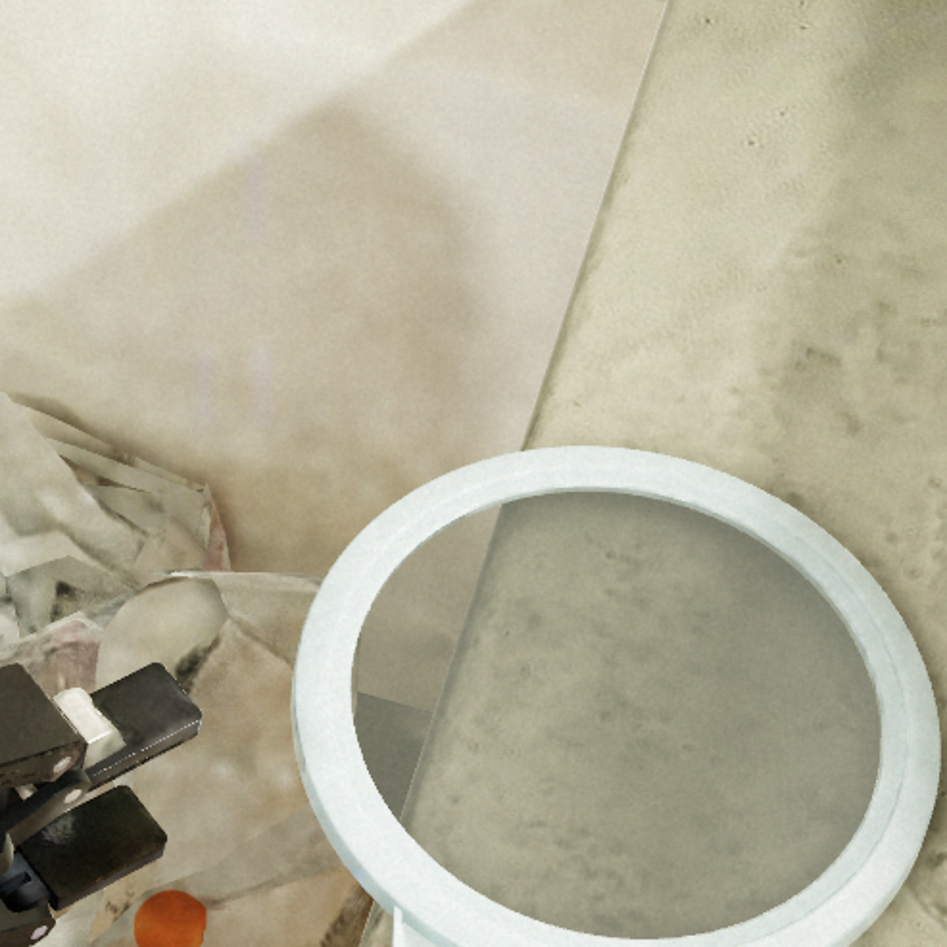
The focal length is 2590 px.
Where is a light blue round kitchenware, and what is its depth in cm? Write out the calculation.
Position in the image: (538, 654)
Opposite edges: (292, 696), (933, 696)
Span in pixels = 933 − 292 = 641 px
Actual span ≈ 18.5 cm
Depth = focal length × actual span ÷ span in pixels = 2590 × 18.5 ÷ 641 = 74.8 cm
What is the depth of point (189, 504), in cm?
146.9
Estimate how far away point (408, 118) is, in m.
1.19
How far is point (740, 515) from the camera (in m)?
0.79
